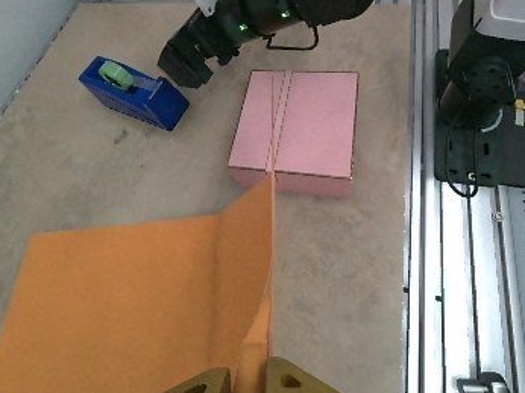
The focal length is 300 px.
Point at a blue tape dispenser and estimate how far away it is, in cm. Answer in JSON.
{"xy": [111, 82], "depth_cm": 44.7}
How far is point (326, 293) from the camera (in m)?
0.33
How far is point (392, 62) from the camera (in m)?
0.45
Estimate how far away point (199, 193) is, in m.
0.41
